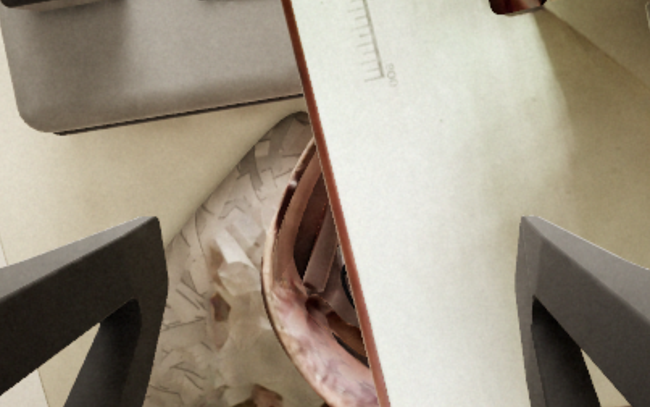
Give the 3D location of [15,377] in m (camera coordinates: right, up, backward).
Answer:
(-0.032, -0.018, -0.085)

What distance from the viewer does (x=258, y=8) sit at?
100.7cm

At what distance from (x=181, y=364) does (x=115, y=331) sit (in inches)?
43.60

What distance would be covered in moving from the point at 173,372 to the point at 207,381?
0.05m

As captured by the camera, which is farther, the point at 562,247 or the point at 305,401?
the point at 305,401

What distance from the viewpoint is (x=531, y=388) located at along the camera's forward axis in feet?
0.38

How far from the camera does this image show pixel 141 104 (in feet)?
3.48

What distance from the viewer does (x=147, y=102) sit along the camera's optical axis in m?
1.06

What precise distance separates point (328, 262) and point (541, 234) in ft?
2.08

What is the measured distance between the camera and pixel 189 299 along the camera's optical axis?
1187mm

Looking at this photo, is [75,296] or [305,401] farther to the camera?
[305,401]

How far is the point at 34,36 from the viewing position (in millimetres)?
1062

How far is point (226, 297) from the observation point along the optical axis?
1176mm

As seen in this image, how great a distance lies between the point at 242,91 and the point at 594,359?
97.7 cm

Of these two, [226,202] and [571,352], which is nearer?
[571,352]

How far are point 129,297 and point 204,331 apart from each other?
1.09m

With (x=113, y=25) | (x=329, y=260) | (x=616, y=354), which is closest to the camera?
(x=616, y=354)

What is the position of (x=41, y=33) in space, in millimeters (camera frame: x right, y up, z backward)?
(-373, 225, -1060)

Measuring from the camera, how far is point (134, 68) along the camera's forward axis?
1.05 m

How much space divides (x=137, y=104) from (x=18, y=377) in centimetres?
101.0

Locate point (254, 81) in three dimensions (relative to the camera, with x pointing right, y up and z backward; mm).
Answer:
(-92, 159, -1028)

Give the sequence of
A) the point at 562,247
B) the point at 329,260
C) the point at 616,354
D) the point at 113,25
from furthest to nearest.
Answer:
the point at 113,25 → the point at 329,260 → the point at 562,247 → the point at 616,354

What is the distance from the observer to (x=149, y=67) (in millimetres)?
1044
